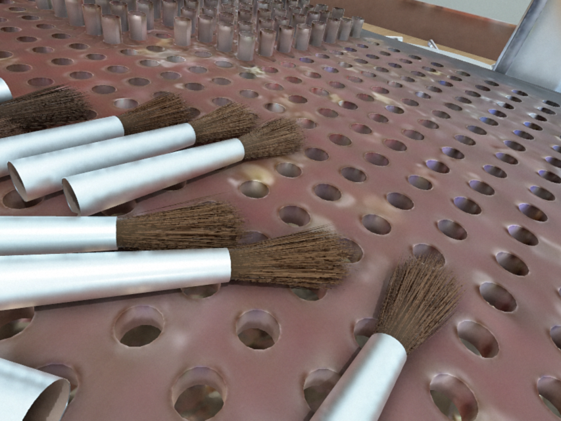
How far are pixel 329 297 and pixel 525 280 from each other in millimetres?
46

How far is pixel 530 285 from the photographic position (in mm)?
81

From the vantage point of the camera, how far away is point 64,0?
168 millimetres

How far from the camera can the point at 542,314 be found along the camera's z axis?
75 millimetres

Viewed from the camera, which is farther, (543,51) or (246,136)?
(543,51)

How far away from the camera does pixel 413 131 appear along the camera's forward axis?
0.441ft

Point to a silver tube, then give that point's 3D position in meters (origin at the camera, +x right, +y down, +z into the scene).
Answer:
(135, 272), at (-0.023, 0.010, 0.058)

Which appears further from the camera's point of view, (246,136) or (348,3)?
(348,3)

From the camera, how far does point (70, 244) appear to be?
0.063 meters

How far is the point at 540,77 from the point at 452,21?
32.5cm

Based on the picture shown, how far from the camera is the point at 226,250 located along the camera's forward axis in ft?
0.212

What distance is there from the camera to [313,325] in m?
0.063

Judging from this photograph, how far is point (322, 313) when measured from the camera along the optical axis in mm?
66

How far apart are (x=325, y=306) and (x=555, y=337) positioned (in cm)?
4.8

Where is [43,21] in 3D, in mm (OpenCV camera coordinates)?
(-106, -85, 163)

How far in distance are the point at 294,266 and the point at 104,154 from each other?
49mm

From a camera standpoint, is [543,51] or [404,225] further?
[543,51]

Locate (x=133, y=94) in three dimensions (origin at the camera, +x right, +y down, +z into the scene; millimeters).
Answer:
(-49, -38, 121)
